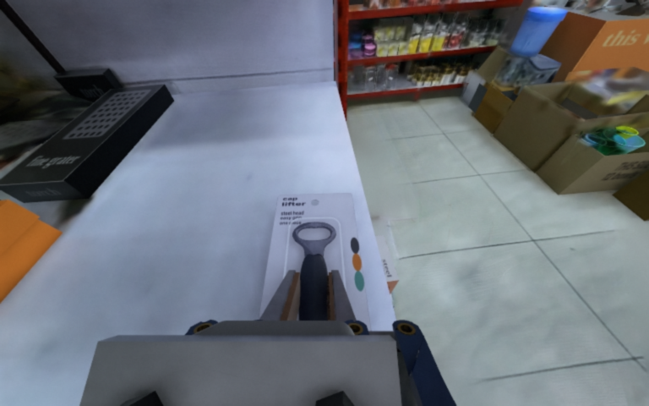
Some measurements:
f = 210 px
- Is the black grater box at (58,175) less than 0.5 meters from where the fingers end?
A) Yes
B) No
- A) Yes
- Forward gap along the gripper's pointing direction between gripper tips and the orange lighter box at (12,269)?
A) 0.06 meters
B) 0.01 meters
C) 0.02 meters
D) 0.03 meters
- A) 0.06 meters
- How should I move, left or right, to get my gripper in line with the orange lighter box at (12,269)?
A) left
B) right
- A) left
